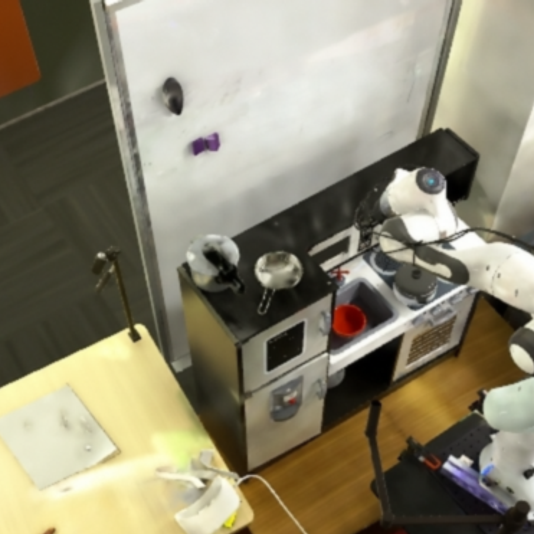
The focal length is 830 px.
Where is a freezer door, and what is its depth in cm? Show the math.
Location: (274, 344)
Edges: (243, 369), (330, 320)
Size in the image = √((330 - 243)² + (369 - 320)²) = 100 px
True size ≈ 26.1 cm
Depth = focal length · true size / size in the image = 830 · 26.1 / 100 = 216.6 cm
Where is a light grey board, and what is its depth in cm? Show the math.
Location: (53, 446)
Edges: (15, 457), (93, 417)
Size in the image = √((93 - 15)² + (457 - 417)²) = 88 px
True size ≈ 26.1 cm
Depth = focal length · true size / size in the image = 830 · 26.1 / 88 = 246.2 cm
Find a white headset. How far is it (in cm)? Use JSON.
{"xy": [209, 505], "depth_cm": 228.0}
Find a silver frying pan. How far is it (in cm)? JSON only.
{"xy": [282, 269], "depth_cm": 217.3}
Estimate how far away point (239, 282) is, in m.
2.043
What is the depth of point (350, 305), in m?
2.548
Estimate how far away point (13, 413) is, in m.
2.610
